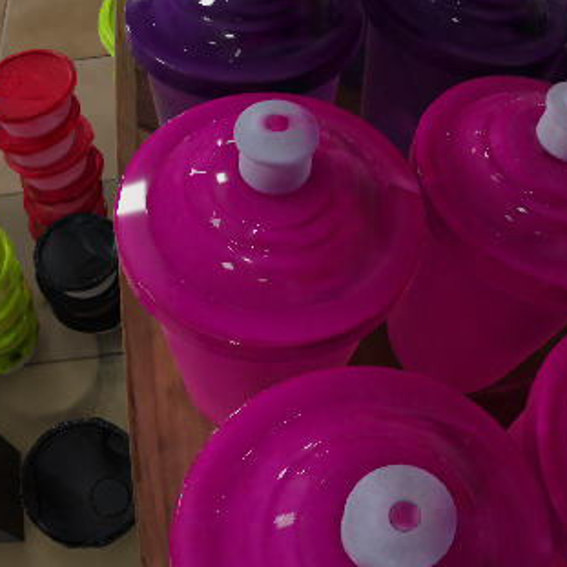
distance camera the surface at (535, 199)
Answer in a sentence.
Answer: It's roughly 20.1 cm from the lens.
From this vantage point, how far off is the surface at (396, 183)? Answer in a sentence.
Answer: I'd say 21.2 cm.
How far is the surface at (245, 128) from where the picture was taken? Tell me briefly.
Answer: About 17.6 cm from the camera.
Distance of the surface at (301, 509) from the lens? Tell me briefly.
Answer: 14.8 cm.
The surface at (301, 509) from the surface at (259, 422), distance? Answer in a sentence.
Answer: My estimate is 3.0 cm.
